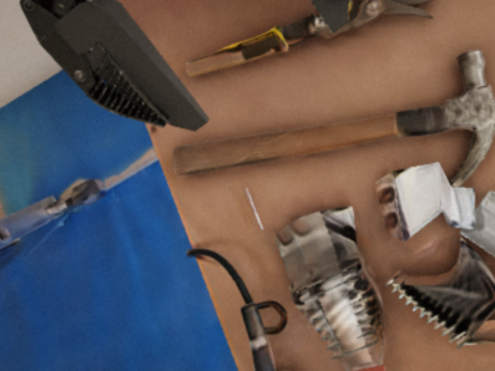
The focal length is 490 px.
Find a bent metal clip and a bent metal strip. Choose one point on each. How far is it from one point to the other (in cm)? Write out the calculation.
Bent metal clip: at (407, 191), depth ≈ 40.3 cm
Bent metal strip: at (486, 331), depth ≈ 38.6 cm
Difference across the image ≈ 12.4 cm
Depth difference = 40.3 − 38.6 = 1.7 cm
Distance = √(difference across the image² + depth difference²) = √(12.4² + 1.7²) = 12.5 cm
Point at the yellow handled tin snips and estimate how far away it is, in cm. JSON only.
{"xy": [377, 5], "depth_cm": 43.6}
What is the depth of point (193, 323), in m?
1.263
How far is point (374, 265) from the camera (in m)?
0.443
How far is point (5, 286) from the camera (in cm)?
146.1
